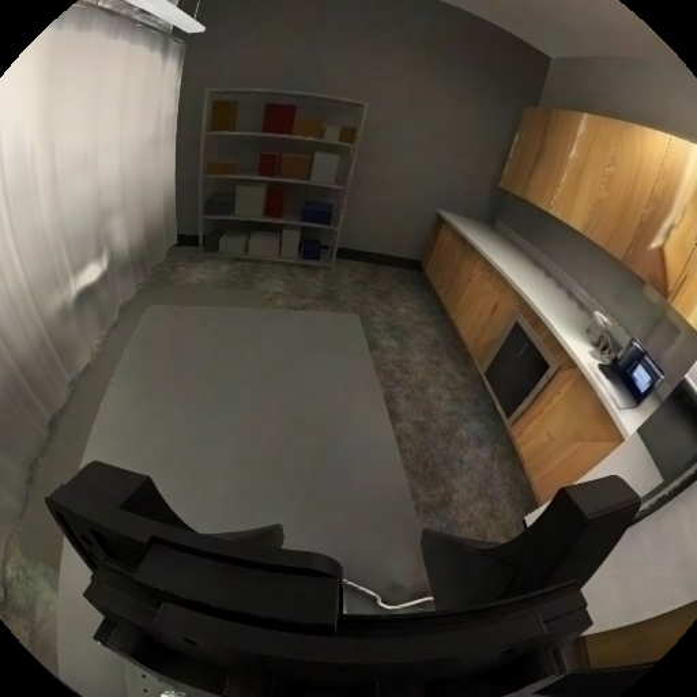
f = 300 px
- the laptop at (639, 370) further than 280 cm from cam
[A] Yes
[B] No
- [B] No
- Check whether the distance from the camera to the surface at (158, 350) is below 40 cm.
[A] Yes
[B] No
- [B] No
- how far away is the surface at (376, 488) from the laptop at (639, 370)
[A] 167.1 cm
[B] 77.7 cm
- [A] 167.1 cm
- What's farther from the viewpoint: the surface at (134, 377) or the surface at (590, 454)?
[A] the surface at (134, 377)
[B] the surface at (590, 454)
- [B] the surface at (590, 454)
